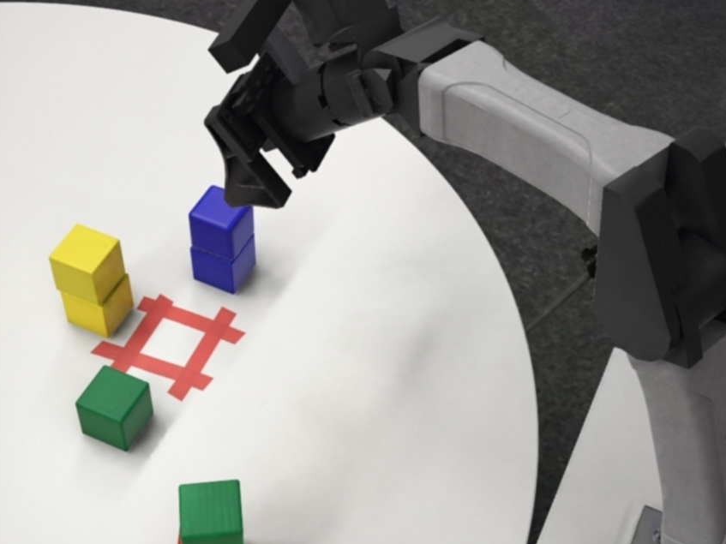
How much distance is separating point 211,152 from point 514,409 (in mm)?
475

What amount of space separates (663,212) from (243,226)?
55.5 cm

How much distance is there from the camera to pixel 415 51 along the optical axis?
2.760 feet

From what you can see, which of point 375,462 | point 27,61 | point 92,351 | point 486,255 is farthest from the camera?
point 27,61

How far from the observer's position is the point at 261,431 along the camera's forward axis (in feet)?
3.634

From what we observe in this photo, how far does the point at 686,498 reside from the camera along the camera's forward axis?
82.8 cm

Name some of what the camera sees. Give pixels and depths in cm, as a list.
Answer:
- green block (216, 533): 92.6 cm
- yellow block (93, 314): 115.0 cm
- blue block (224, 224): 114.6 cm

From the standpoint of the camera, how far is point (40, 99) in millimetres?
1404

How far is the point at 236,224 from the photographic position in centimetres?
115.1

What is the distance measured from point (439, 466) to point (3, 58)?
77.2cm

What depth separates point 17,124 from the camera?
137.3 centimetres

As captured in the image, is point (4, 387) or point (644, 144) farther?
point (4, 387)

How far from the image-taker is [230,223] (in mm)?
1147

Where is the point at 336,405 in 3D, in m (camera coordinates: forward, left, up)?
(1.130, 0.026, -0.129)

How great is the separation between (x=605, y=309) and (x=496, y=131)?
0.142 metres

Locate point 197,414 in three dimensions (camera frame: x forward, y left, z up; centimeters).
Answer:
(111.8, 15.8, -13.6)

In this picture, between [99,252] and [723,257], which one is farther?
[99,252]

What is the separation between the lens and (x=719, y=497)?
2.655ft
